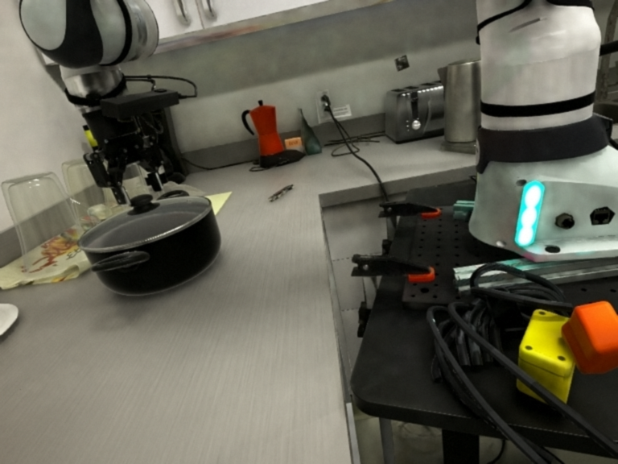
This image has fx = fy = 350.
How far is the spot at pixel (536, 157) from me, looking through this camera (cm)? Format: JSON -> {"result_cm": 38.3}
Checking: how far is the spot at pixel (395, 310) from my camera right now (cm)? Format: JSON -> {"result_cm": 43.5}
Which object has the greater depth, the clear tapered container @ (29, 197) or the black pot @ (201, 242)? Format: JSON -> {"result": "clear tapered container"}
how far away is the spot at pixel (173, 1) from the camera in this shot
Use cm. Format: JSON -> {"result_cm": 103.6}
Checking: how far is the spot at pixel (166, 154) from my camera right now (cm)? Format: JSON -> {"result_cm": 148.5}
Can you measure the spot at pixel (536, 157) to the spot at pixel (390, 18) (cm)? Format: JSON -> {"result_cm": 125.2}
